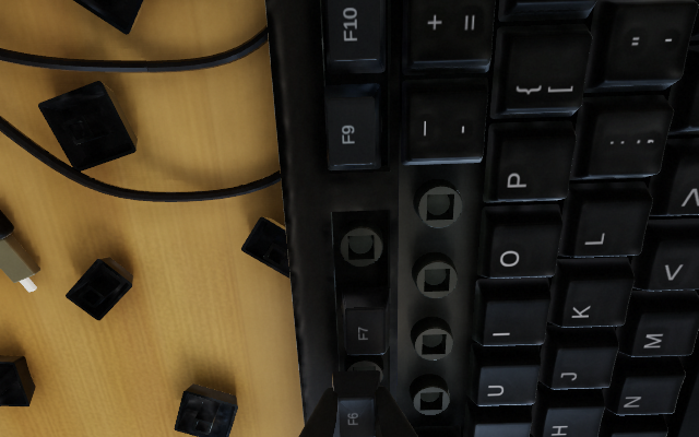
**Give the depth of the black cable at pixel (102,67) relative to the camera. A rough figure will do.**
10 cm

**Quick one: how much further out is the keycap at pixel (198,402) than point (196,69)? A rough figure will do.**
4 cm

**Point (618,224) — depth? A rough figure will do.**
9 cm

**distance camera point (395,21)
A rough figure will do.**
8 cm

